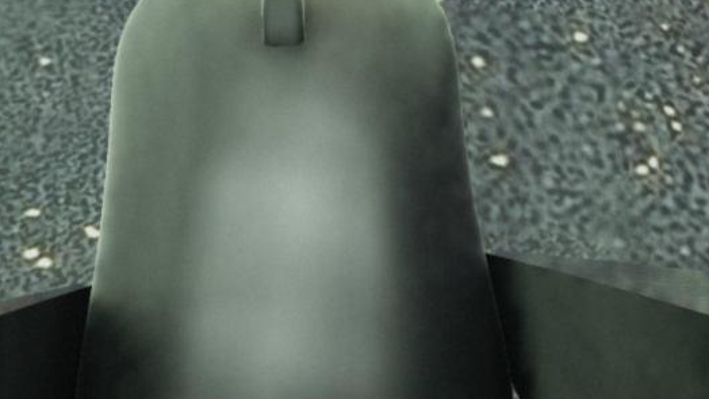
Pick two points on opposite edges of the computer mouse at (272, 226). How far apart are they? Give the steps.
Real span ≈ 5.7 cm
Edges: (100, 226), (478, 226)
Span in the image = 478 - 100 = 378 px
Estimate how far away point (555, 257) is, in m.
0.094
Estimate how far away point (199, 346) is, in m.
0.081
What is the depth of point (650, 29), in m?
0.311
